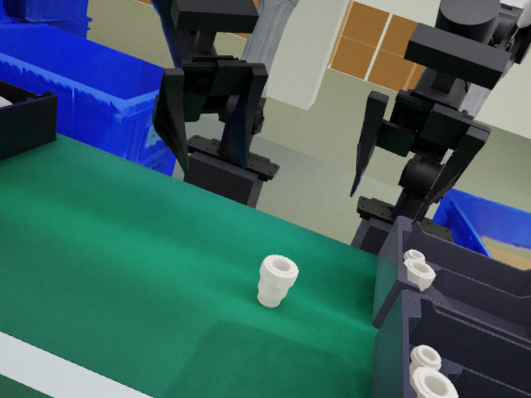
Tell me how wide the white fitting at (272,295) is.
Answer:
Roughly 37 mm.
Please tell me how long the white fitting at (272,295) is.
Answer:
Roughly 65 mm.
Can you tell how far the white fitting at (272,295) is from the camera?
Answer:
Roughly 518 mm.
